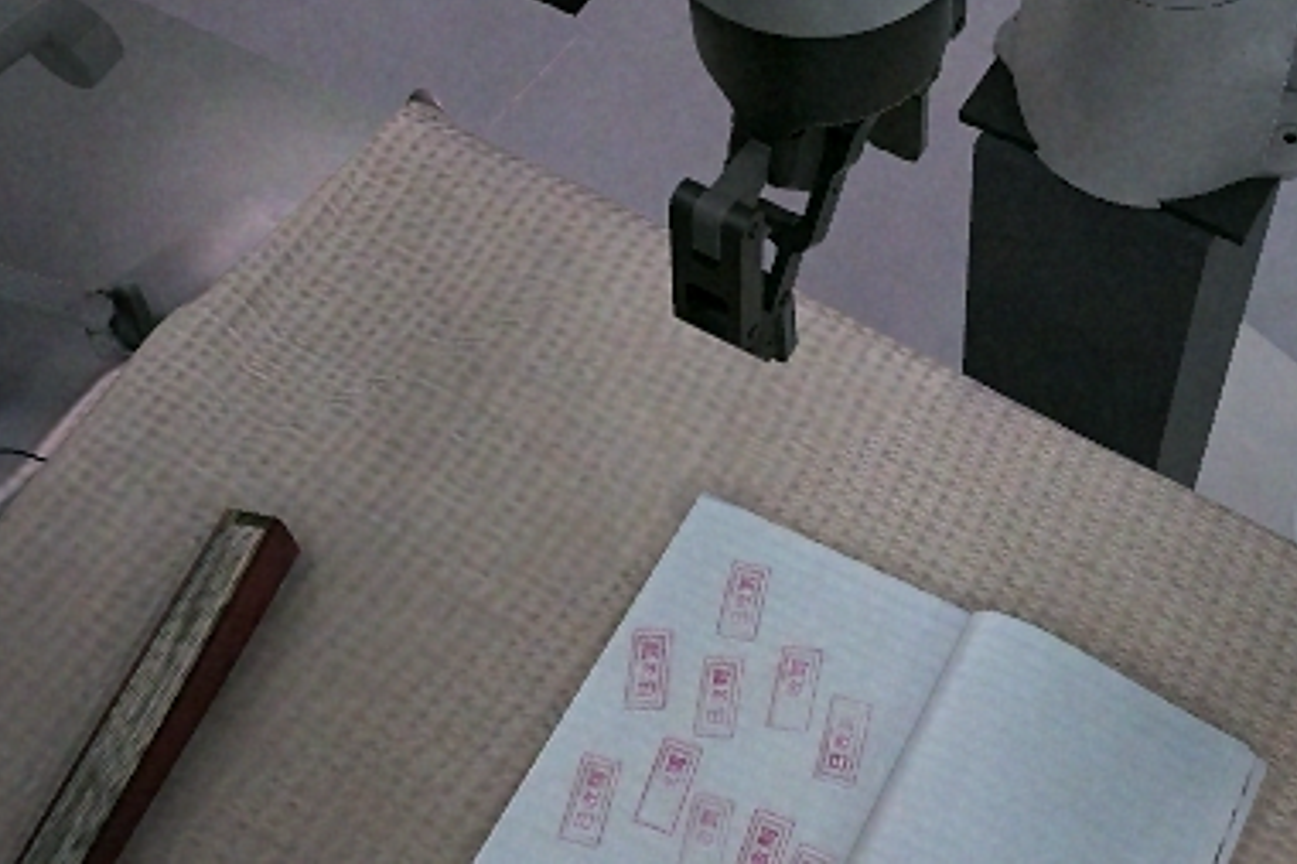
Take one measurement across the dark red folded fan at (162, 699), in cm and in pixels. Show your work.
Physical size ~ 3.8 cm
Edges: (126, 678), (200, 722)
Apparent size = sqrt((200 - 126)**2 + (722 - 678)**2) = 86 px
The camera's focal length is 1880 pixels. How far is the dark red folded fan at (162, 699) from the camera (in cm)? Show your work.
Distance = focal length * physical size / apparent size = 1880 * 3.8 / 86 = 83.1 cm
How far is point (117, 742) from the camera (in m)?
0.815
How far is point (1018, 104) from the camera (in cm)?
103.0
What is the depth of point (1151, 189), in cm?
98.9
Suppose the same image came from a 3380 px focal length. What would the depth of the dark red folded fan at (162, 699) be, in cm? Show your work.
Distance = focal length * physical size / apparent size = 3380 * 3.8 / 86 = 149.3 cm
